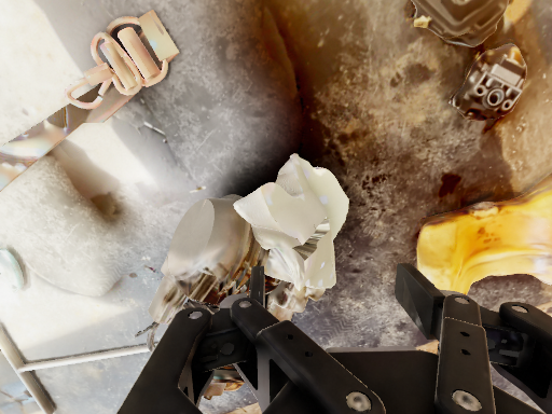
Q: Distance of pixel (229,308) from the lens? In meters, please. Return JSON.
A: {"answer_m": 0.122}
Q: Looking at this photo, what's the depth of the carburettor seen at (505,74)? In meters, please. Return JSON.
A: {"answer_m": 0.299}
Q: What's the depth to pixel (262,331)? In meters, please. Return JSON.
A: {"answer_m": 0.093}
Q: Pixel (313,358) and the carburettor seen at (505,74): distance? In meters, please. Return JSON.
A: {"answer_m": 0.362}
Q: Is distance camera to pixel (321,408) smaller than 0.05m? Return JSON.
A: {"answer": false}
Q: How far is it from pixel (42,155) over to pixel (533,328)? In meters, please. Return JSON.
A: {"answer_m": 0.483}
Q: Roughly how far is pixel (229,308) from pixel (325,403) in the actual scene? In meters, please. Return JSON.
A: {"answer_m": 0.062}
Q: closer to camera: pixel (42,155) or pixel (325,403)? Return JSON.
A: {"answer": "pixel (325,403)"}
